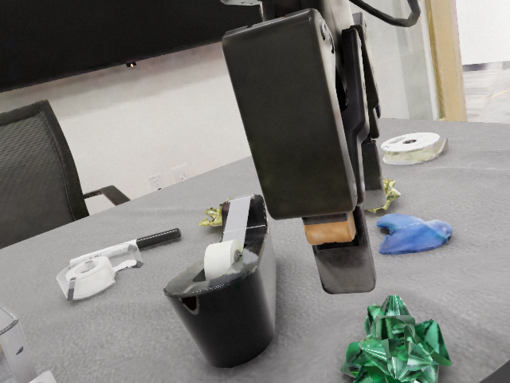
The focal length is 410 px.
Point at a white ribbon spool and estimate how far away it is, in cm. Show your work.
Location: (410, 152)
Opposite edges: (383, 153), (448, 143)
Span in pixels = √((448 - 383)² + (153 - 143)²) = 66 px
Physical span ≈ 9.0 cm
Depth = focal length × physical span / span in pixels = 410 × 9.0 / 66 = 55.9 cm
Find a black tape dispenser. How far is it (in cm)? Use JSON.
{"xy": [237, 298], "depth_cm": 25.3}
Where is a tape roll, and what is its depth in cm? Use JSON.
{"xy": [95, 278], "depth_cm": 41.9}
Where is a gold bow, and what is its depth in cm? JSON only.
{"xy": [217, 211], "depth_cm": 49.1}
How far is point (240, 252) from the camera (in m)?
0.314
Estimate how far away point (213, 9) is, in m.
1.774
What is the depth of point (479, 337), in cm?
24.9
